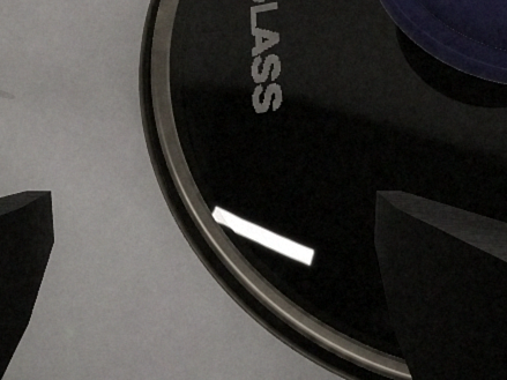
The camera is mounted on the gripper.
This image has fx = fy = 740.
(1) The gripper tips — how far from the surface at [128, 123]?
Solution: Distance is 179 millimeters.
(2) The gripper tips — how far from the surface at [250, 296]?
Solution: Distance is 70 millimeters.
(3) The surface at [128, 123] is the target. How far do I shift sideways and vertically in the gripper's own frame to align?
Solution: The gripper should go 42 millimeters to the left and 29 millimeters down.
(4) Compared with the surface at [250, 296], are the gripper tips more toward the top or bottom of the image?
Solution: The gripper tips are closer to the top edge than the surface at [250, 296].
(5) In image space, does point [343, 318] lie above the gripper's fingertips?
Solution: No.
